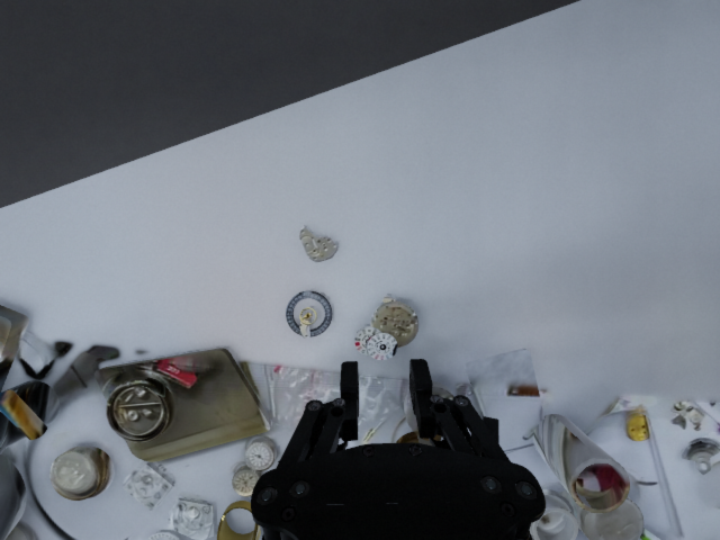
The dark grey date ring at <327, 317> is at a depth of 0.205 metres.
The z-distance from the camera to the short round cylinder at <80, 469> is 0.205 metres.
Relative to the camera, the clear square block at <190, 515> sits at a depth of 0.214 metres.
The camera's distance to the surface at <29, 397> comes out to 0.198 metres.
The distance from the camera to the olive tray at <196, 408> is 0.206 metres.
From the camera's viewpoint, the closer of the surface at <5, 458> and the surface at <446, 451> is the surface at <446, 451>.
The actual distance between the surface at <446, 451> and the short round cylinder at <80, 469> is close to 0.206 metres.
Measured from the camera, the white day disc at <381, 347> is 0.202 metres away.
